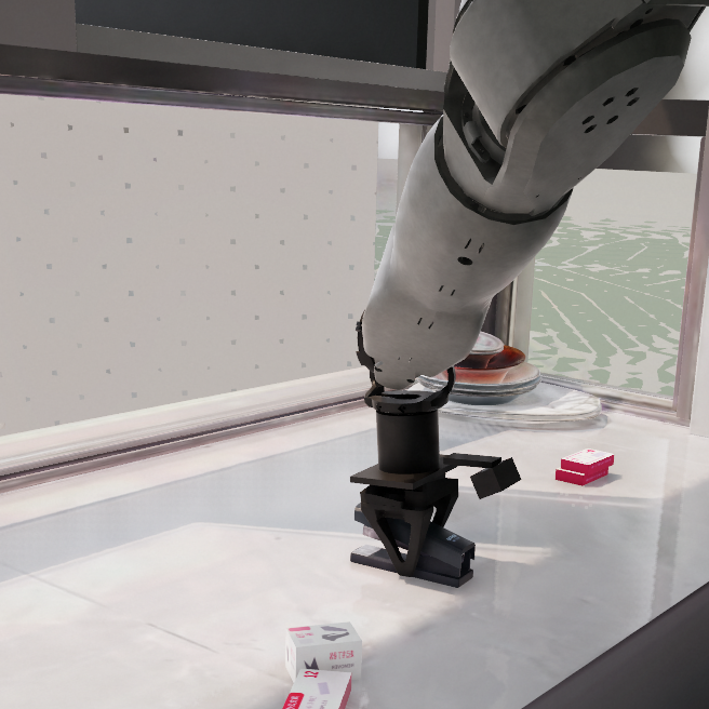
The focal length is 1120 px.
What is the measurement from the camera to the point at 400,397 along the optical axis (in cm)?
103.5

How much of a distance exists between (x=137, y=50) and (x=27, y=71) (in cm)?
14.6

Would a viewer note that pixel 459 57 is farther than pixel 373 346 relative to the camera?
No

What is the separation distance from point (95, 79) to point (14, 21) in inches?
4.23

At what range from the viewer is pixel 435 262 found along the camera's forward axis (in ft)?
2.523

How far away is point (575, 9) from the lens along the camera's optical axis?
555mm

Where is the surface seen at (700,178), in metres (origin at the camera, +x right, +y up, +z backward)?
(0.496, 0.250, -1.603)

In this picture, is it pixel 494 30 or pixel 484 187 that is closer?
pixel 494 30

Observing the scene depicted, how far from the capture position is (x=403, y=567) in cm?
102.7

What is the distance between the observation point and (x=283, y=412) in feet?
5.226

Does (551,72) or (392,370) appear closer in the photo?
(551,72)

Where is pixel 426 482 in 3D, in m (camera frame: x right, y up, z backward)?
(0.065, -0.114, -0.994)

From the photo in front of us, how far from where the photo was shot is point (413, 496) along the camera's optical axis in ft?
3.270

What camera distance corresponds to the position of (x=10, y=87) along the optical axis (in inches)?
47.89

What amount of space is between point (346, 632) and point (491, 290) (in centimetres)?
27.7

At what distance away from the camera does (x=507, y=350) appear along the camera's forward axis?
5.804 ft

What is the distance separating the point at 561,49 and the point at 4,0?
79.5 cm

